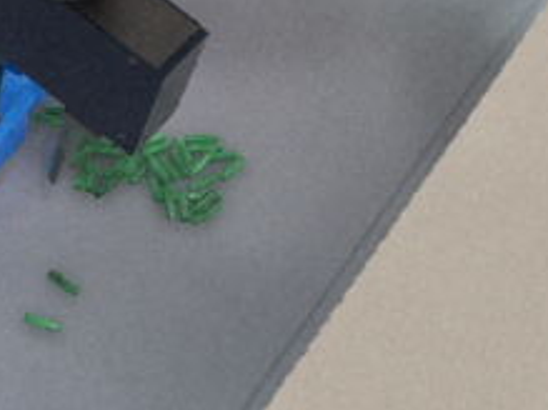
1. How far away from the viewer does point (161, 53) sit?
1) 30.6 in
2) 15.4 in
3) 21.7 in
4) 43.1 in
3)
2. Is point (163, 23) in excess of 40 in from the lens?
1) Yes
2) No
2)
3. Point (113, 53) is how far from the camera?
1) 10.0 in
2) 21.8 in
2)
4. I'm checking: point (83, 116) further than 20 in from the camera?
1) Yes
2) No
1)
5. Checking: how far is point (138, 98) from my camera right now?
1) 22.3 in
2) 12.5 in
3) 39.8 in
1)
